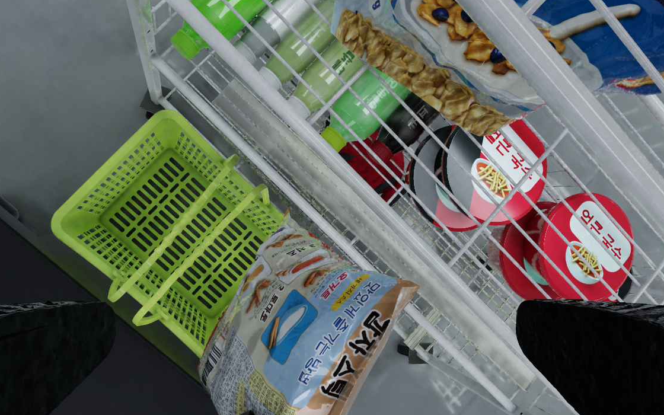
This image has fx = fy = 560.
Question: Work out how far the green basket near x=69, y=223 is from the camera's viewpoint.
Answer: I'd estimate 83.9 cm.

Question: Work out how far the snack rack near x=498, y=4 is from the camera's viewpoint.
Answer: I'd estimate 16.7 cm.

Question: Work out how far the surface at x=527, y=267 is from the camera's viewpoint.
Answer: I'd estimate 71.4 cm.

